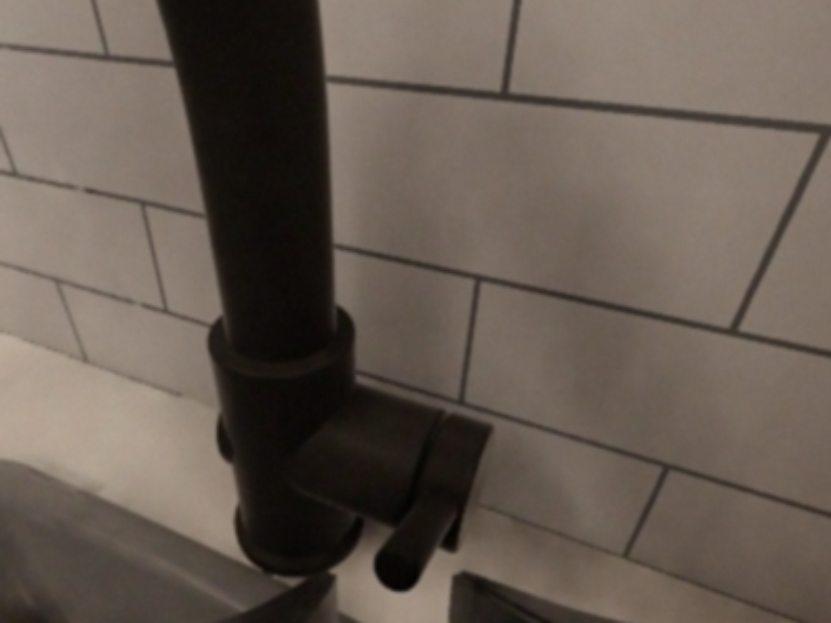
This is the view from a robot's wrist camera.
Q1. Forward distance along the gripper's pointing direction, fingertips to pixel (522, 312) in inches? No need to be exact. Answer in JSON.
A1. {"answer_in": 2}

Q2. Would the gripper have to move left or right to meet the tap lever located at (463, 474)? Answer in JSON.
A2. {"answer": "right"}

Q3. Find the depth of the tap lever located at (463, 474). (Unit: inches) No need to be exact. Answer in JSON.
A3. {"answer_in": 4}

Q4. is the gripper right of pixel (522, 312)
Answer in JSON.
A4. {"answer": false}

